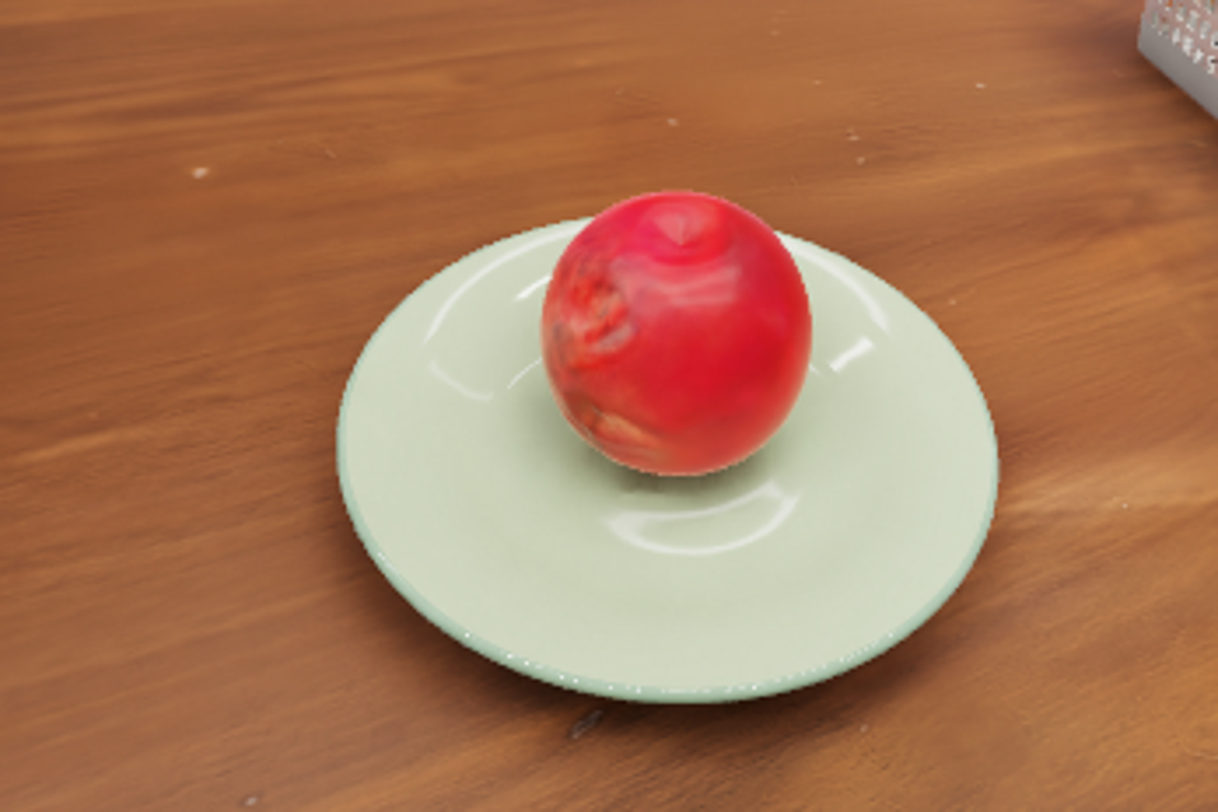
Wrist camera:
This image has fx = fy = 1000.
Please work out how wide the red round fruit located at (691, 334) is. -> 72 mm.
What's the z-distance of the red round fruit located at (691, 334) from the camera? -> 245 mm.
